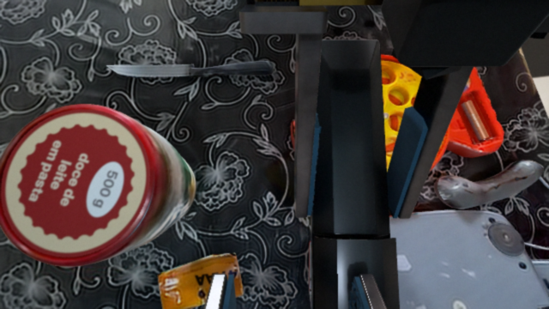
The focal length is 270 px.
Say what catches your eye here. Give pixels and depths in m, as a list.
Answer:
- copper-coloured battery [470, 112]: 0.290 m
- knife [255, 65]: 0.316 m
- grey toy handset [494, 191]: 0.271 m

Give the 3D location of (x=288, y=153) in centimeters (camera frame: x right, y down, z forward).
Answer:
(1.6, -0.1, 31.1)

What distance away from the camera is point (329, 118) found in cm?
14.7

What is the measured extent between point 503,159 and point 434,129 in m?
0.278

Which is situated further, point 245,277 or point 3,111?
point 3,111

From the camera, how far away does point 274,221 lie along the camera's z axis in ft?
0.980

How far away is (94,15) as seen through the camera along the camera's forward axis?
0.340m

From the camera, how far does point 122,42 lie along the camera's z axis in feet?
1.095

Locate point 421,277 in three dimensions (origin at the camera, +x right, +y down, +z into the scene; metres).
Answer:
(0.127, 0.106, 0.236)

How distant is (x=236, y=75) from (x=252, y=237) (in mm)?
187

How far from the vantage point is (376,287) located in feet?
0.367

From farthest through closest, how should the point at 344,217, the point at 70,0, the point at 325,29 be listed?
1. the point at 70,0
2. the point at 344,217
3. the point at 325,29

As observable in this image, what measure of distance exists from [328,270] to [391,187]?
0.053 m

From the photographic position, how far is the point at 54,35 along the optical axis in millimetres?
335

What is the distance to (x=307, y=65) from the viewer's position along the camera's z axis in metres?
0.099

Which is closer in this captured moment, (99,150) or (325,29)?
(325,29)

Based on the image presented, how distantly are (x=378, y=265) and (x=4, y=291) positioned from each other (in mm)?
378

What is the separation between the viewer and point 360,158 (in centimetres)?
14.3
